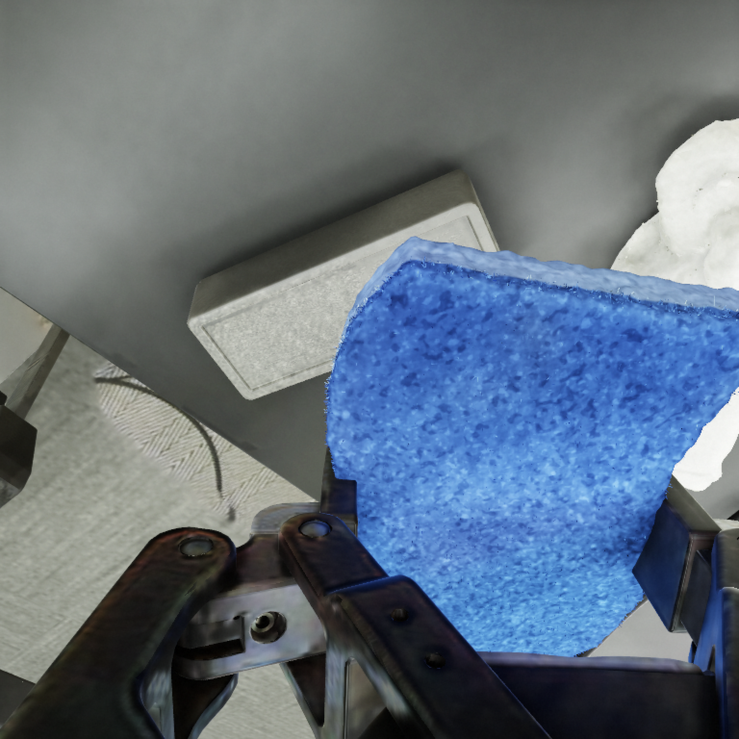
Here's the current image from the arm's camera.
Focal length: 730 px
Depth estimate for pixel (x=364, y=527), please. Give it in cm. approx. 14.9cm
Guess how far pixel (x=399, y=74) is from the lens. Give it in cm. approx. 26.5cm
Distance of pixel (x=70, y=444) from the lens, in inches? approx. 54.6in
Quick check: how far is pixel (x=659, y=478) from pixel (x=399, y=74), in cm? approx. 18.4cm
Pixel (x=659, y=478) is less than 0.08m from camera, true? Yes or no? no
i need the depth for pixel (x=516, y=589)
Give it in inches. approx. 6.4in
